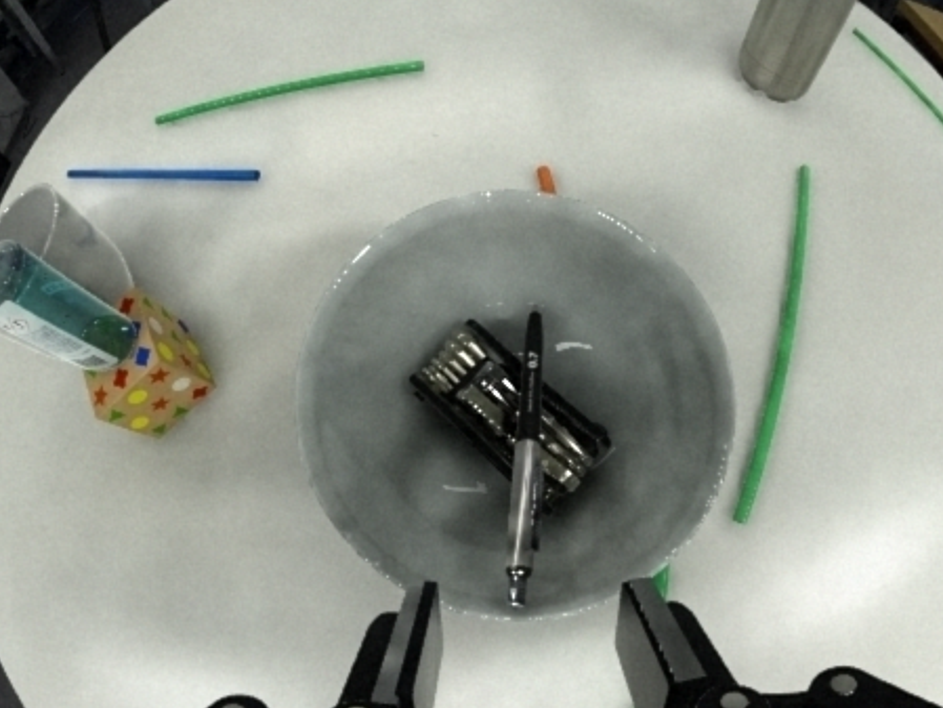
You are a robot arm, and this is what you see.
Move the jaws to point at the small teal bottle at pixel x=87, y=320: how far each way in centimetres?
Left: 18.9 cm, then up: 6.4 cm.

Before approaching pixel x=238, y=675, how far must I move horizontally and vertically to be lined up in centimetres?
Left: 14.8 cm, then down: 12.8 cm.

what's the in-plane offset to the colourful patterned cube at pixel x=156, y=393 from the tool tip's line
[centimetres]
Left: 18.5 cm, then up: 2.6 cm.

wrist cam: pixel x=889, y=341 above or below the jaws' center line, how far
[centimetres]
Up: 4.6 cm.

